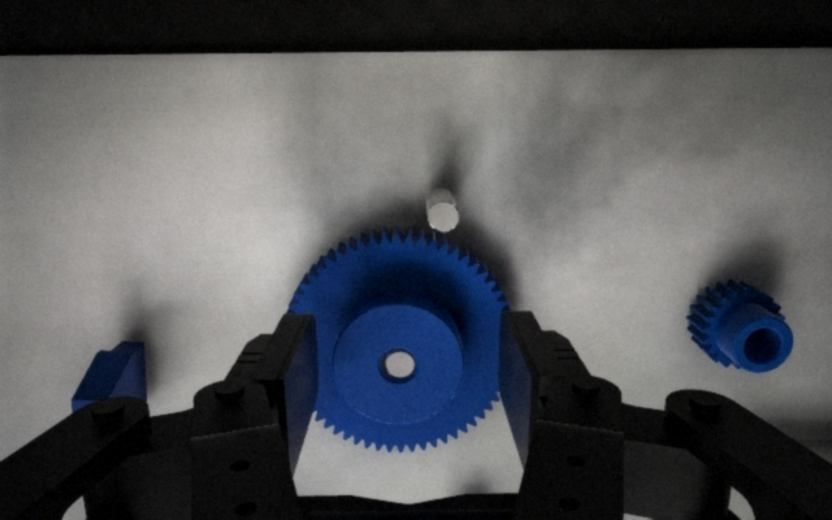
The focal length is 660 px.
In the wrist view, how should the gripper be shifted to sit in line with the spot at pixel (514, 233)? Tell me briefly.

2.9 cm right and 2.3 cm up, roughly.

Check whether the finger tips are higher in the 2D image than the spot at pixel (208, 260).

No.

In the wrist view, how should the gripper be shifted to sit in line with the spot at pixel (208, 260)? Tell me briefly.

5.4 cm left and 1.5 cm up, roughly.

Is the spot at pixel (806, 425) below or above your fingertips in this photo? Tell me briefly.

The spot at pixel (806, 425) appears below the fingertips in the photo.

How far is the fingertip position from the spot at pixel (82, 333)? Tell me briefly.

The fingertips are 9.6 cm from the spot at pixel (82, 333).

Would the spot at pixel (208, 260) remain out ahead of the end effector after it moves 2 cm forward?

Yes.

